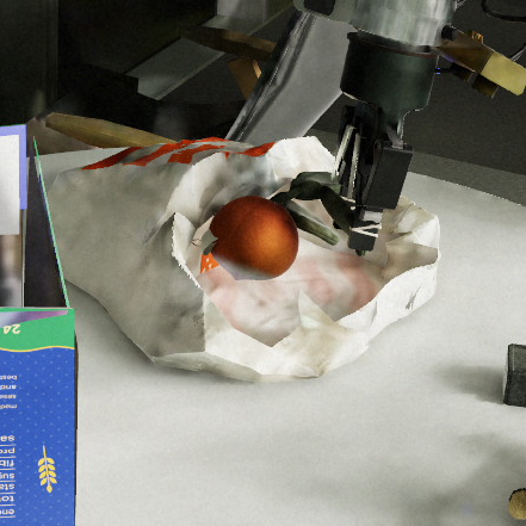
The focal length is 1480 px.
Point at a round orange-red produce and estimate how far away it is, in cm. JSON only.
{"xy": [255, 221], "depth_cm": 123.8}
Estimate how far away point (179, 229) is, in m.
1.253
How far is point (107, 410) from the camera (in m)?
1.144
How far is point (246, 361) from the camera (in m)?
1.174
